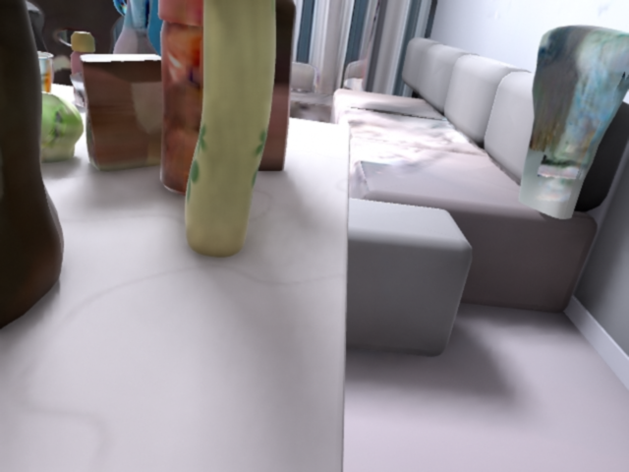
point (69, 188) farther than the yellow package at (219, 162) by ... 12.6 cm
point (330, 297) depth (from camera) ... 37.8 cm
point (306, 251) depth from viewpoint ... 44.2 cm
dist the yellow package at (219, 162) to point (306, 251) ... 11.3 cm
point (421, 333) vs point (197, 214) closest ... Point (197, 214)
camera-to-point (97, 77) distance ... 51.1 cm
